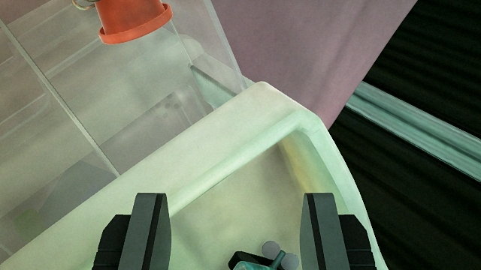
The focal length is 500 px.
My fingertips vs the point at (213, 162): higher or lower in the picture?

Lower.

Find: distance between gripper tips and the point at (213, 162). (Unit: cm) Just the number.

4.8

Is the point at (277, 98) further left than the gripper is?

No.

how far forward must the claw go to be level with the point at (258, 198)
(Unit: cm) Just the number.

6.8

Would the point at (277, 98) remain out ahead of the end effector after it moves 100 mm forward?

No.

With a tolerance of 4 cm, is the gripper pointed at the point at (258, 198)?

No.

